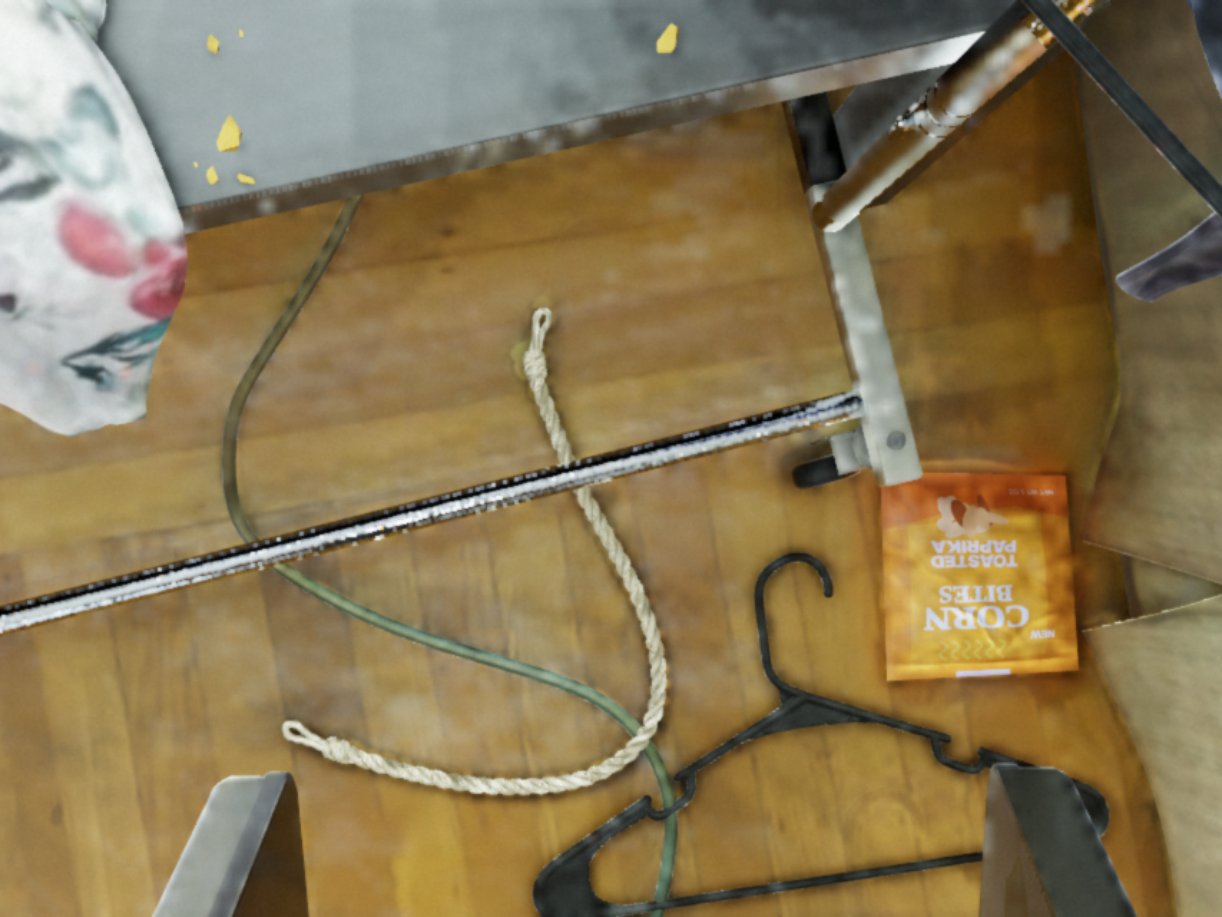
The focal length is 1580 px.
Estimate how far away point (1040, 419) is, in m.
1.150
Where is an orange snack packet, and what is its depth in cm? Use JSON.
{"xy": [989, 618], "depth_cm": 111.2}
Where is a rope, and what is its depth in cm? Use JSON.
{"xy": [466, 783], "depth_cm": 109.0}
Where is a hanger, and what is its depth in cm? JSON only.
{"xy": [569, 874], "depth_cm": 110.2}
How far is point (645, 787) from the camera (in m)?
1.114
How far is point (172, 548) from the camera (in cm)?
109.1
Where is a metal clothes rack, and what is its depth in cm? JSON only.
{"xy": [917, 136], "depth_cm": 78.2}
